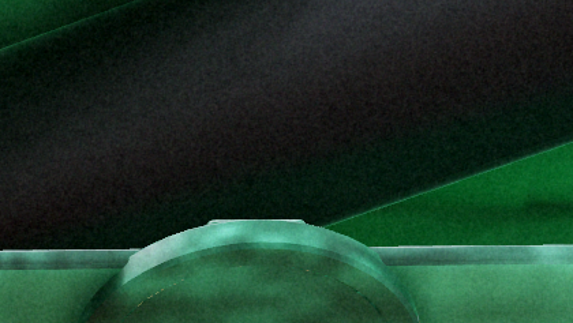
Distance of the spot at (116, 265) from the lens?
[A] 22.0 cm [B] 10.9 cm
A
The spot at (516, 78) is how far from the camera?
[A] 25.3 cm [B] 82.2 cm [C] 45.6 cm
A
Is the spot at (138, 108) less than 20 cm away from where the picture was taken?
[A] No [B] Yes
A
